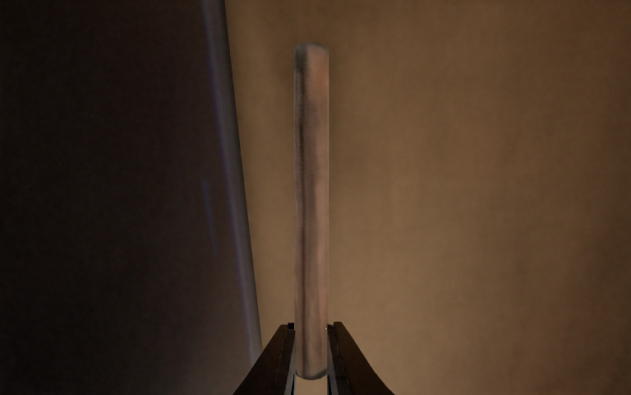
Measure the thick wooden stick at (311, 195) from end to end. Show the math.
True size: about 10.0 cm
Edge pixels: (311, 42), (311, 379)
Size in the image = 379 - 42 = 337 px
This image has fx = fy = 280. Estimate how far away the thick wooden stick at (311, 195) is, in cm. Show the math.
Depth = focal length * true size / size in the image = 280 * 10.0 / 337 = 8.3 cm
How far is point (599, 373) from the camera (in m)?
0.160
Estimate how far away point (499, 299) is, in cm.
14.5
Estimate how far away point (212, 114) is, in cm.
9.3
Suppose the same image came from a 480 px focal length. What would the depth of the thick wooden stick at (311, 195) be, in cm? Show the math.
Depth = focal length * true size / size in the image = 480 * 10.0 / 337 = 14.2 cm
